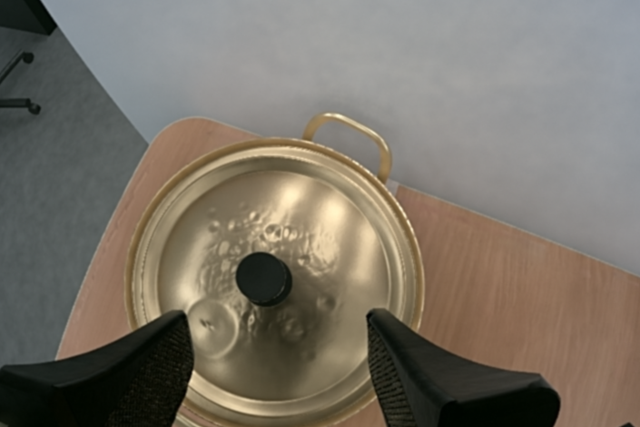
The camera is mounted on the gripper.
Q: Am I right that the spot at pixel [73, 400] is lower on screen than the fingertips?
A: yes
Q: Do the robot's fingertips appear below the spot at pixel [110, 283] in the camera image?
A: yes
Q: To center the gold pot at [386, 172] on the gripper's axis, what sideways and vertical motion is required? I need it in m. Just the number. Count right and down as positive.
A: (0.055, -0.044)
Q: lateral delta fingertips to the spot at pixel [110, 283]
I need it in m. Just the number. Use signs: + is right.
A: -0.151
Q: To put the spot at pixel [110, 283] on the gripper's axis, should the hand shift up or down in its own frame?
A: down
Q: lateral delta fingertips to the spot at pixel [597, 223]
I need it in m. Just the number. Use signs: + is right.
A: 0.226
